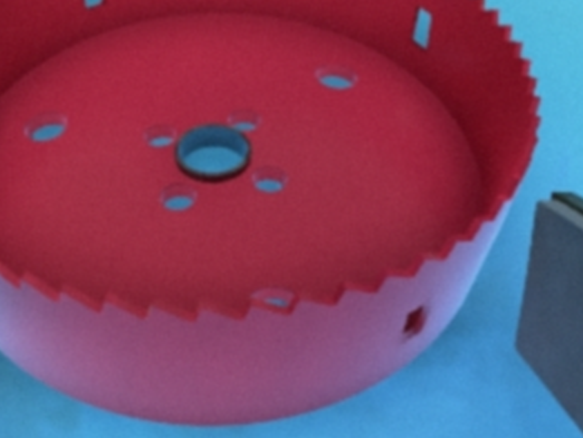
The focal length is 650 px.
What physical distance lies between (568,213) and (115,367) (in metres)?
0.063

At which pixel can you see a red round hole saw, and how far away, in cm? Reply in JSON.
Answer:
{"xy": [175, 16], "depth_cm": 16.9}

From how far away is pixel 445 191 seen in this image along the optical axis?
0.434 ft

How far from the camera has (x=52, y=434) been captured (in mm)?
96

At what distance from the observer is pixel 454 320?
0.116 metres

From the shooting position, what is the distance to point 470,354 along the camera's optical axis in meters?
0.112

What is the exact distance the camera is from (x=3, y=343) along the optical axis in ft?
0.319

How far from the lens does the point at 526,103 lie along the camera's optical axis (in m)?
0.110

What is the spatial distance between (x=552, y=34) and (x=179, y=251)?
139mm

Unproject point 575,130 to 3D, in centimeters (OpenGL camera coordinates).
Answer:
(7.3, 2.4, -15.7)

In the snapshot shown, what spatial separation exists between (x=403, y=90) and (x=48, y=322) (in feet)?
0.340

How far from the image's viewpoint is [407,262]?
4.70 inches

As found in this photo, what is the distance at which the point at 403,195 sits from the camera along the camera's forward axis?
0.428 ft

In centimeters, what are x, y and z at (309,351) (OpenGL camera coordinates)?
(0.2, -1.7, -8.5)
